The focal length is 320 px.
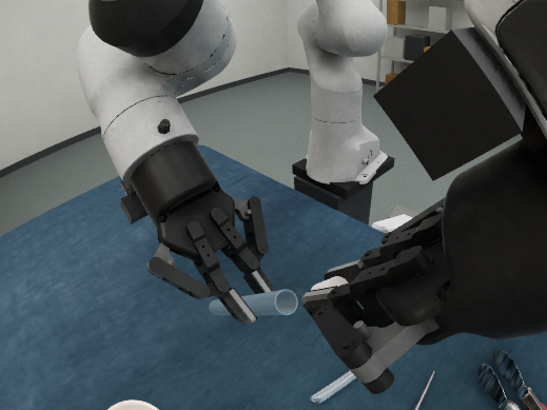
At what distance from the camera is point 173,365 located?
0.383 meters

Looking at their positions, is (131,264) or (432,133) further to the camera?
(131,264)

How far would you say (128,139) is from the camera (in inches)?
10.00

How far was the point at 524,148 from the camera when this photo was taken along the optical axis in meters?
0.077

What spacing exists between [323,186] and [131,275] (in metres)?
0.449

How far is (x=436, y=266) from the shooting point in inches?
4.56

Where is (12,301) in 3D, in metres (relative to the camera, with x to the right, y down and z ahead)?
(-0.514, 0.205, 0.455)

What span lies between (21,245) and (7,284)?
0.131 m

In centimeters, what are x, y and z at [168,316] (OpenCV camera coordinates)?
(-16.4, 17.4, 45.2)

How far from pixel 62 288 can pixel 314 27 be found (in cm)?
69.2

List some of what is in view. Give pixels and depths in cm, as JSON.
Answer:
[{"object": "clear ridged rod", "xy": [319, 399], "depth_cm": 32.2}, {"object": "clear tube", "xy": [267, 306], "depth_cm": 25.2}]

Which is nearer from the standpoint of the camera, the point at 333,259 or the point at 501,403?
the point at 501,403

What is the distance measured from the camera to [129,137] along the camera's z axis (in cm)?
25.4

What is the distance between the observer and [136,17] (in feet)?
0.567

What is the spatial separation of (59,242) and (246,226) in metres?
0.537

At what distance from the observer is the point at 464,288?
8.6 centimetres

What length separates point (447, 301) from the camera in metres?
0.093
